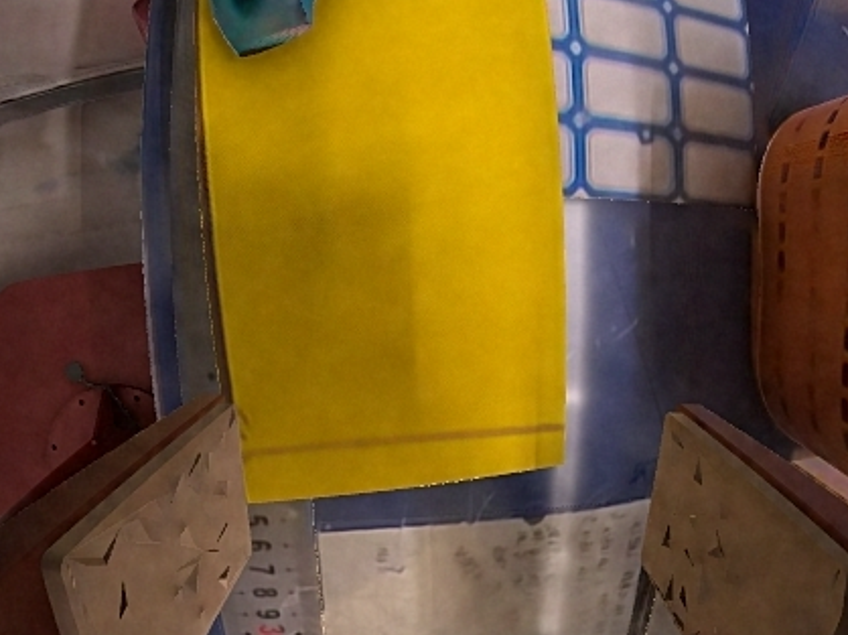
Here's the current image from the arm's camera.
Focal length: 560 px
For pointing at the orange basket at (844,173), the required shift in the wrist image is up.
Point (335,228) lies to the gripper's left.
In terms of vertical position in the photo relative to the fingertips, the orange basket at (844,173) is further up.
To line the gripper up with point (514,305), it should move 0.016 m to the right and 0.016 m up.
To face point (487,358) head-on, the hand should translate 0.010 m to the right and 0.004 m up.
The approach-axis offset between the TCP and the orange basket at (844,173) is 0.075 m.
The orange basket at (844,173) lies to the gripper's right.
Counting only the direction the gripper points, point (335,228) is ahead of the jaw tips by 0.056 m.
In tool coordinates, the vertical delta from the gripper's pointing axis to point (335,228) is 0.034 m up.
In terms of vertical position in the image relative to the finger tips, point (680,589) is further down.
